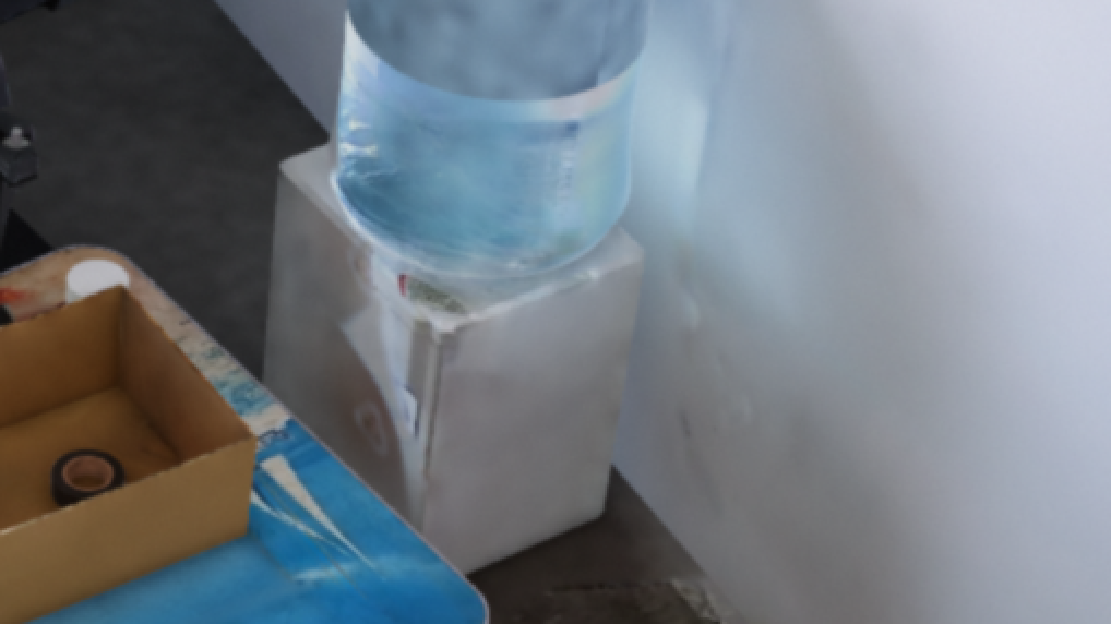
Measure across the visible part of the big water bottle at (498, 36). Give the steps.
Actual size ≈ 26.4 cm
Edges: (347, 19), (643, 53)
Size in pixels = √((643 − 347)² + (53 − 19)²) = 298 px
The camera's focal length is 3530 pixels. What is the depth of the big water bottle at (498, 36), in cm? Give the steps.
Distance = focal length × actual size ÷ size in pixels = 3530 × 26.4 ÷ 298 = 312.7 cm
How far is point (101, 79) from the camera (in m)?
3.998
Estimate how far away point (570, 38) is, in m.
3.048
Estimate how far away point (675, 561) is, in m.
3.455
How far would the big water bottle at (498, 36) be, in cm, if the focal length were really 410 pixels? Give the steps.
Distance = focal length × actual size ÷ size in pixels = 410 × 26.4 ÷ 298 = 36.3 cm
